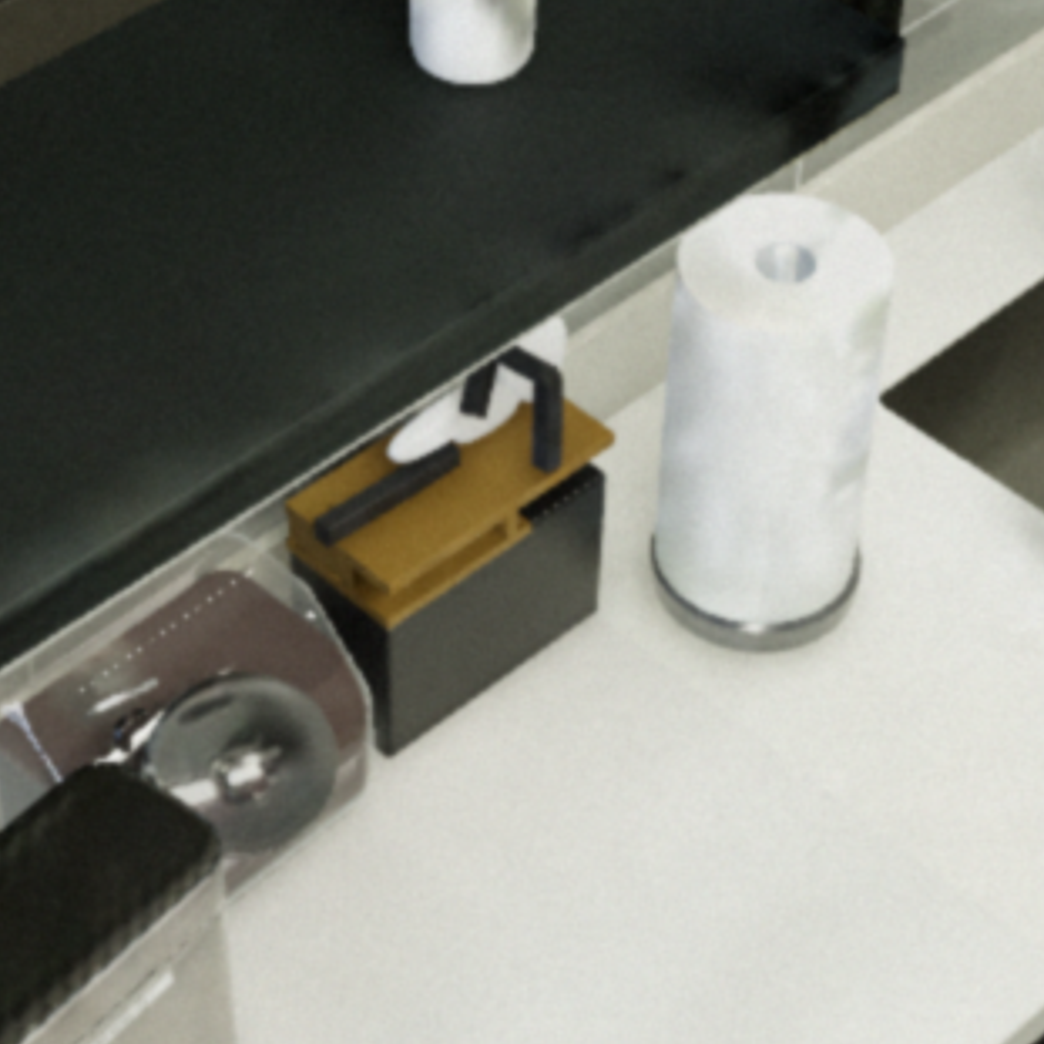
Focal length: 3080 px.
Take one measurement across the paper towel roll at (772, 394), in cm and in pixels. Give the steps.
Actual size ≈ 32.6 cm
Opposite edges: (752, 623), (791, 195)
Size in pixels = √((791 - 752)² + (623 - 195)²) = 430 px
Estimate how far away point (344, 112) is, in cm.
176.5
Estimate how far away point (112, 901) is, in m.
1.894
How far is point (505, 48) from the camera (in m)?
1.766
